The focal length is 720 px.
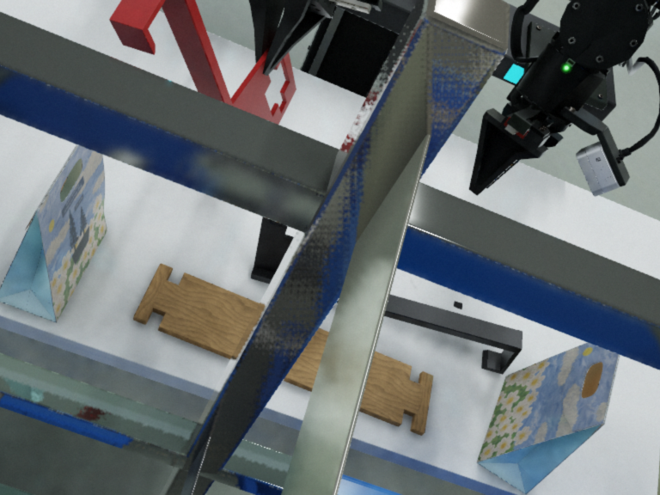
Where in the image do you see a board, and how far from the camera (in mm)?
[190,302], 715 mm

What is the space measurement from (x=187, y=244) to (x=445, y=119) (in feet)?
1.582

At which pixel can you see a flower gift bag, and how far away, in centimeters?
(53,263), 60.9 centimeters

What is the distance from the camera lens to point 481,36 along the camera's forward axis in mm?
297

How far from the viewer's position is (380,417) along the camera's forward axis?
718 millimetres

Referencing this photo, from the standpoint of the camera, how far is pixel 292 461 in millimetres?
349

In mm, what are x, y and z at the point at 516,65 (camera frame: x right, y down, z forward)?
(253, -247, 982)

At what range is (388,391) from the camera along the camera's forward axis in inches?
28.95

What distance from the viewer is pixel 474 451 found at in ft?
2.429

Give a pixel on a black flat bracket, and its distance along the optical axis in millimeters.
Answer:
[418, 313], 767 millimeters

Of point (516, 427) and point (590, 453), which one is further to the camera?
point (590, 453)

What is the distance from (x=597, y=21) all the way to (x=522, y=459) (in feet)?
1.364

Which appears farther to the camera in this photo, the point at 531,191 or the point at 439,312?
the point at 531,191

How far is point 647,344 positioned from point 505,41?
0.227 metres

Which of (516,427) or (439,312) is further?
(439,312)

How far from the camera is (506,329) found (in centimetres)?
77.6

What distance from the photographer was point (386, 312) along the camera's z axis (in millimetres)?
762

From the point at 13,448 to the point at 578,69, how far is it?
1.172 m

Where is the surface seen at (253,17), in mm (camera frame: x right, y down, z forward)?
(-69, -210, 656)

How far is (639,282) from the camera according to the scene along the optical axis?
0.435 metres
